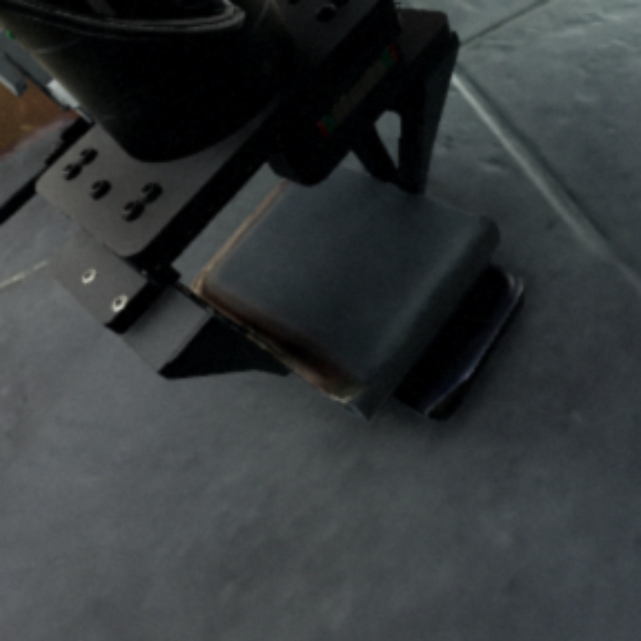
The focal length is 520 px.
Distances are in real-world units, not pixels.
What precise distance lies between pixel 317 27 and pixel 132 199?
0.222ft

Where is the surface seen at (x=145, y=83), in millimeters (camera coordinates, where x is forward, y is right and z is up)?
(115, -38, 52)

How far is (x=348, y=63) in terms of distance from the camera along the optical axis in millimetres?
134

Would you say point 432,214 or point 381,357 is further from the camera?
point 432,214

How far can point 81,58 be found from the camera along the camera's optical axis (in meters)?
0.112

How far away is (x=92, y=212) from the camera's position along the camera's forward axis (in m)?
0.138

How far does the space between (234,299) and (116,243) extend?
94mm

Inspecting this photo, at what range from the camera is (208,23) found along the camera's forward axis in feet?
0.277

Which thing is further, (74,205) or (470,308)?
(470,308)

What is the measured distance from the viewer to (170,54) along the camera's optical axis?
0.366 feet

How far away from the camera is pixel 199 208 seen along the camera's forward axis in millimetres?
125

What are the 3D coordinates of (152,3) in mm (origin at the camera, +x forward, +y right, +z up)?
(104, -33, 64)

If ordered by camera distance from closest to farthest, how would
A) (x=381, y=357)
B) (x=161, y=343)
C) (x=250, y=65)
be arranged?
1. (x=250, y=65)
2. (x=161, y=343)
3. (x=381, y=357)

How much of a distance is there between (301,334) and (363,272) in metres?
0.034

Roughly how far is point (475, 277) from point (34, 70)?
17.5 centimetres

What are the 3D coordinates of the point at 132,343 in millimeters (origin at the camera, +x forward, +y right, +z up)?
(147, -50, -6)

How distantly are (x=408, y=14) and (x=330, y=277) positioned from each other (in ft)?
0.312

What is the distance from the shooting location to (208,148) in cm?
13.0

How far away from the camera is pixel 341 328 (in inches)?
7.43

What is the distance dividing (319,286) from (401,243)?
0.036m

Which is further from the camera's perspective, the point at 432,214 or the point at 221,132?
the point at 432,214

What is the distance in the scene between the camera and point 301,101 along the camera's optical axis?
0.131 m

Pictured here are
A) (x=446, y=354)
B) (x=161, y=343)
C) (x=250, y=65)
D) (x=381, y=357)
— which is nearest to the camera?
(x=250, y=65)
